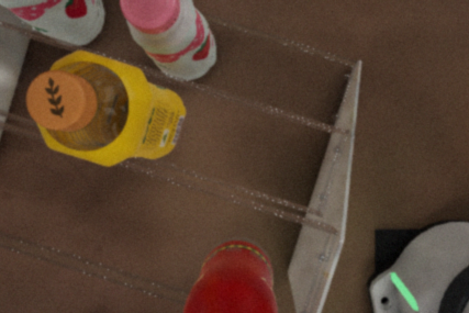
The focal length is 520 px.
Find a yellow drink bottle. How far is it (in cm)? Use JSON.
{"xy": [155, 126], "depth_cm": 36.6}
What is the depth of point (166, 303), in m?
0.567
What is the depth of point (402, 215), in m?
0.563
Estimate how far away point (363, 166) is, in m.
0.562
